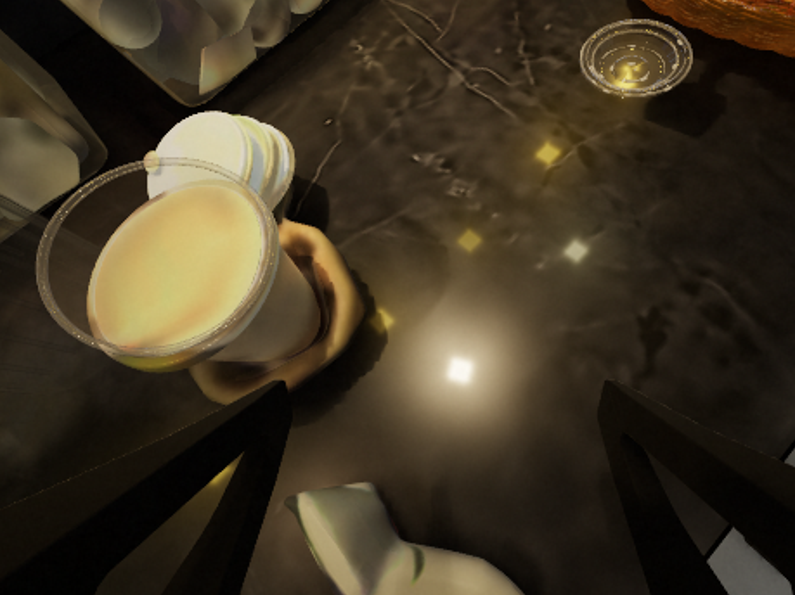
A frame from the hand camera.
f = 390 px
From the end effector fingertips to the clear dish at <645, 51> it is 14.2 inches.
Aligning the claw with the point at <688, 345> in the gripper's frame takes 5.9 inches to the right and 2.4 inches down.
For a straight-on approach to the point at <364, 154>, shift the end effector 2.7 inches to the left and 1.2 inches up.
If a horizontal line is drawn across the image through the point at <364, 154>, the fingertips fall below it.
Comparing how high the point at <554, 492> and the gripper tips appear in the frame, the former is lower.
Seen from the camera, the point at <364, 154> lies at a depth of 13.2 inches.
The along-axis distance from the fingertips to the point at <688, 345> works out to 4.4 inches.
